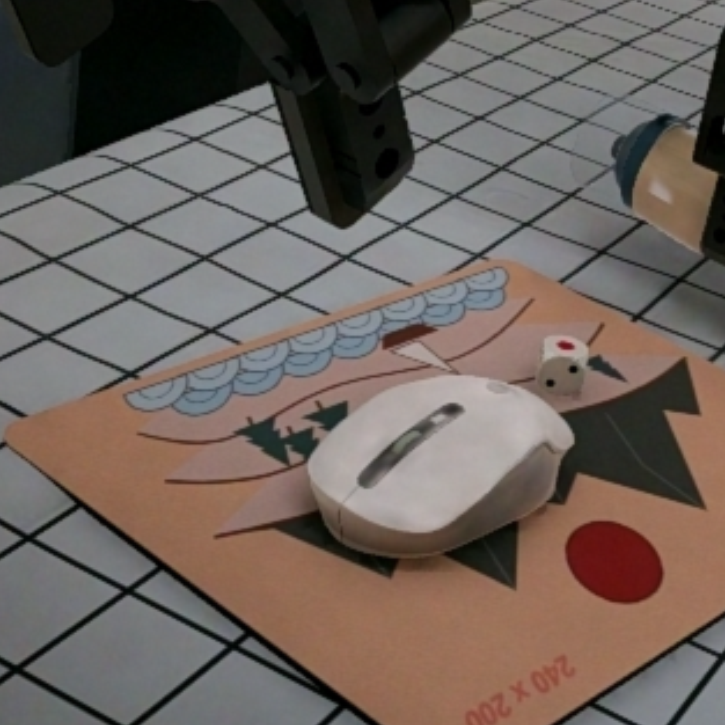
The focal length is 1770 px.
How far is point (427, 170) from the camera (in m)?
0.84
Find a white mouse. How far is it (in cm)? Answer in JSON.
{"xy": [489, 452], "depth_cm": 55.7}
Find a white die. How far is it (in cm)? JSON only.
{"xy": [559, 374], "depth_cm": 65.3}
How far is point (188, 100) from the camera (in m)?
1.11
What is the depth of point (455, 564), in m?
0.55
